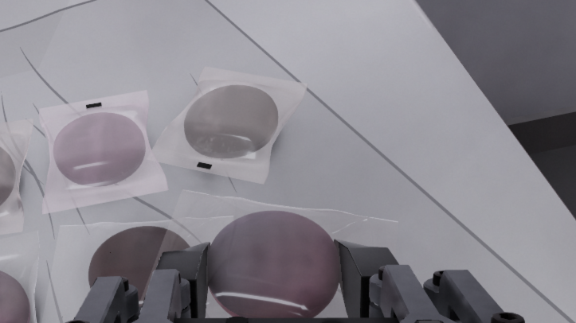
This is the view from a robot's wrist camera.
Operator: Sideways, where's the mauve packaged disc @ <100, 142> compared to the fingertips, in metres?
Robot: left by 0.081 metres
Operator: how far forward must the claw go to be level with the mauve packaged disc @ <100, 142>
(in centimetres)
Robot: 9.9 centimetres
